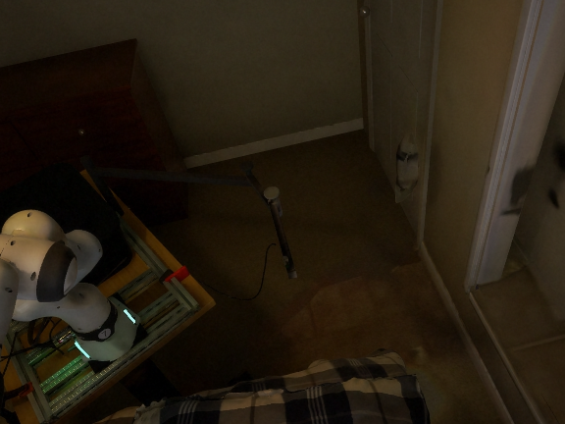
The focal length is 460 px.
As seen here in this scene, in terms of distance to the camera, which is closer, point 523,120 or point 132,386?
point 523,120

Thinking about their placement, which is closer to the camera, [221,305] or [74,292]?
[74,292]

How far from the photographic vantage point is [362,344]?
81.57 inches

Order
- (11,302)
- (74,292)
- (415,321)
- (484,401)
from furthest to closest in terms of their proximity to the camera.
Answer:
1. (415,321)
2. (484,401)
3. (74,292)
4. (11,302)

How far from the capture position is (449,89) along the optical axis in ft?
5.147

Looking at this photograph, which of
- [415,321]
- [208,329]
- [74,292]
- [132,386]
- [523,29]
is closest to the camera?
[523,29]

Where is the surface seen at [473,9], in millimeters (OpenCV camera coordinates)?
(542, -575, 1281)

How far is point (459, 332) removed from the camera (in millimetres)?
2013

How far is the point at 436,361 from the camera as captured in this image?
6.415 feet

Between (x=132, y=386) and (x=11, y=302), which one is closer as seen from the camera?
(x=11, y=302)

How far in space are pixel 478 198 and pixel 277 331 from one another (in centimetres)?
113.2

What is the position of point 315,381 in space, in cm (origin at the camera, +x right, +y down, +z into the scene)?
(9.6, 49.0, 132.9)

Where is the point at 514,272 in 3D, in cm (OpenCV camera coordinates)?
(91.3, 23.8, 176.6)

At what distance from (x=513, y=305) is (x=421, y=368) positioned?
19.67 inches

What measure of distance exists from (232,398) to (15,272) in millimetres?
649

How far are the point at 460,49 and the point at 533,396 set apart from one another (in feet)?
3.724

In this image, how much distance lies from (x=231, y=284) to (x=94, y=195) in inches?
39.21

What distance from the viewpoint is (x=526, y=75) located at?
43.18 inches

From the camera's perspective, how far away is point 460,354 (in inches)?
77.05

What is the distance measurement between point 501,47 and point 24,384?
1601mm

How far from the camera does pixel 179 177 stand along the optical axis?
1.540 m

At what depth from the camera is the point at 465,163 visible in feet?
5.178

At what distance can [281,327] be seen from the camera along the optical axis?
7.231 feet
